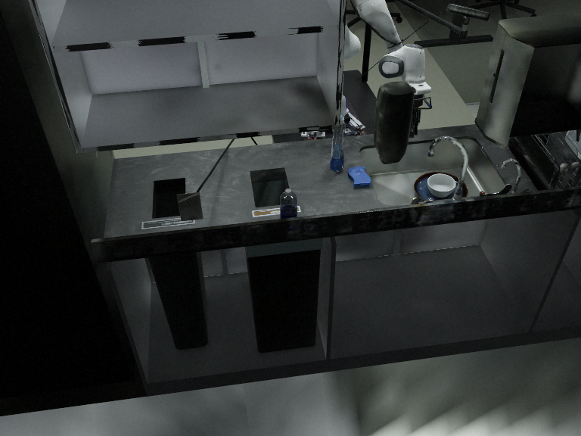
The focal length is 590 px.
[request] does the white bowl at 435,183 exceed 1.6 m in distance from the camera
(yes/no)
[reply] Yes
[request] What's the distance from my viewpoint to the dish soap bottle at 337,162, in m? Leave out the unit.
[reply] 2.36
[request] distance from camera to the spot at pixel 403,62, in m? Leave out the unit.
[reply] 2.26
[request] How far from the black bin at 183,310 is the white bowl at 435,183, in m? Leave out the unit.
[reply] 1.21
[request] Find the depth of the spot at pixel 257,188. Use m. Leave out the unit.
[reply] 2.62
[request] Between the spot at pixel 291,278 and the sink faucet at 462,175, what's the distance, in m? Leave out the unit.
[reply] 0.77
